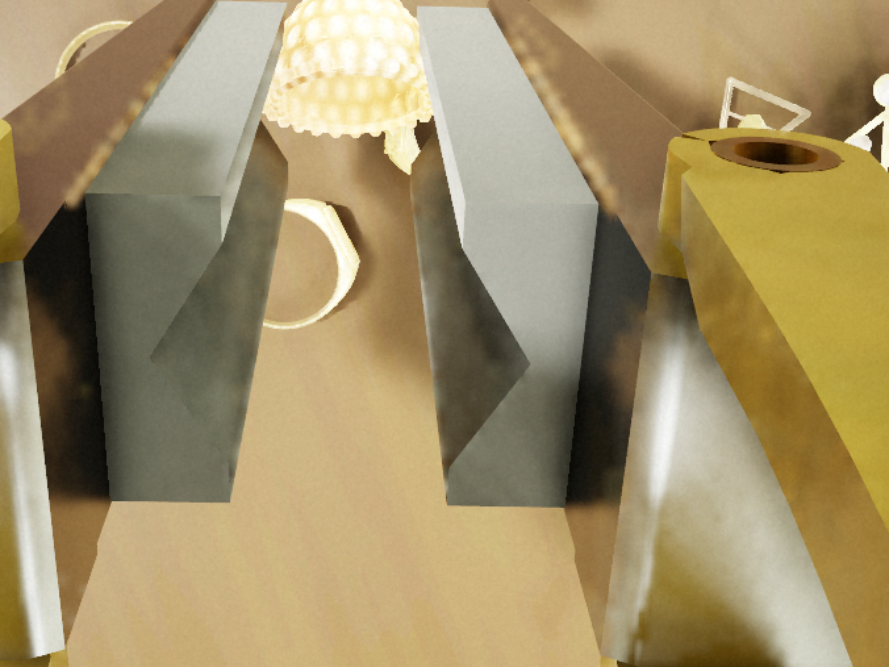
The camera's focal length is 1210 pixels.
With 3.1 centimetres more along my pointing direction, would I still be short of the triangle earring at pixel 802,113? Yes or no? yes
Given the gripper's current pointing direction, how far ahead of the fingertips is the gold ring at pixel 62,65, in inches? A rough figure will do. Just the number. 2
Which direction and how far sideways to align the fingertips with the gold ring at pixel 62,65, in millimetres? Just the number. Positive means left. +43
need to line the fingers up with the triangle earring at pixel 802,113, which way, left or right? right
